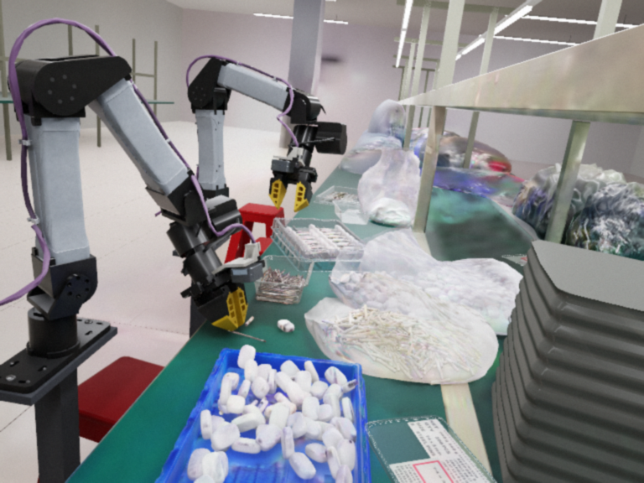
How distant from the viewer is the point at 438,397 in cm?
73.4

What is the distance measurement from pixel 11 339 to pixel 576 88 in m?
2.445

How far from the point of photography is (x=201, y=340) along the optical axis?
82.6 centimetres

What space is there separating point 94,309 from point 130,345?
451mm

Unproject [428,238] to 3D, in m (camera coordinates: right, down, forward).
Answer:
(0.347, -0.010, 1.627)

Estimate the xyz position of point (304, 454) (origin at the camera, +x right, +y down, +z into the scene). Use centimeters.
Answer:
(-2.0, 24.8, 58.4)

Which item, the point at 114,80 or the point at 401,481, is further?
the point at 114,80

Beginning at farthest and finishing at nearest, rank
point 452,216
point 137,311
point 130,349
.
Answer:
point 137,311
point 130,349
point 452,216

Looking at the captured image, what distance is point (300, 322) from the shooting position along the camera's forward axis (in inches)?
36.54

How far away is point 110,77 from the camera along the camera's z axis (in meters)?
0.649

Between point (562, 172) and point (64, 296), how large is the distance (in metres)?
1.465

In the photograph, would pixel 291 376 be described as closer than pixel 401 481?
No

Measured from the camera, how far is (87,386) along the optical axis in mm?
1122

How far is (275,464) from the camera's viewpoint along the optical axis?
0.566 m

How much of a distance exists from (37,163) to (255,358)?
1.297 ft

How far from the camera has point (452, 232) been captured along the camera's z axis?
173.9 cm

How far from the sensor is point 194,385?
70.0cm
